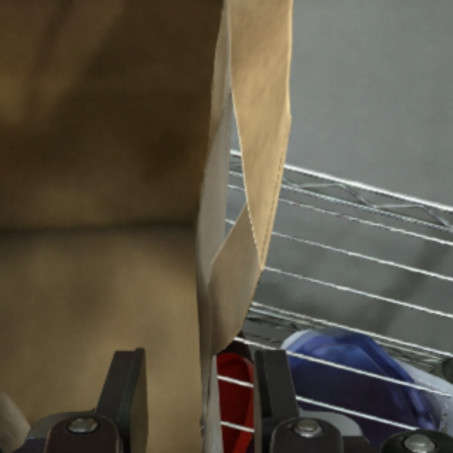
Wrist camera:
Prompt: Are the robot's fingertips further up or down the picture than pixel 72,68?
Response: In the picture, the robot's fingertips appear further down.

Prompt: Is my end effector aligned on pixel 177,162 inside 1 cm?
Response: no

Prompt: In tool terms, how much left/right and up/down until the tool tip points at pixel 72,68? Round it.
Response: Jog 8 cm to the left and 7 cm up.

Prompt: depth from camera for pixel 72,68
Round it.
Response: About 41 cm from the camera.

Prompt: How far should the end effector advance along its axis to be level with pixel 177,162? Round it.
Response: 34 cm more.

